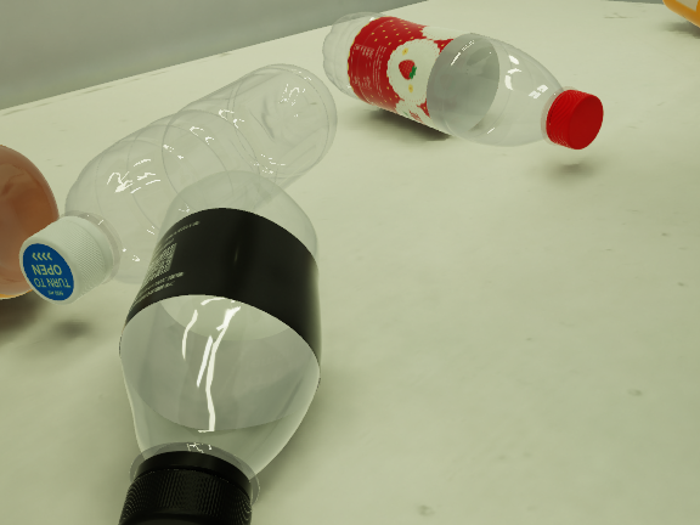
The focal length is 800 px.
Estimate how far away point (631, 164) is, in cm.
47.2
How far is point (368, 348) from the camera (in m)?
0.309
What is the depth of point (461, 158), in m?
0.496
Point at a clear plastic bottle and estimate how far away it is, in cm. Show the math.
Position in the image: (373, 63)
Edge pixels: (429, 126), (461, 31)
Span in pixels = √((461 − 429)² + (126 − 31)²) = 100 px
Actual span ≈ 6.2 cm
Distance = focal length × actual span ÷ span in pixels = 800 × 6.2 ÷ 100 = 49.6 cm
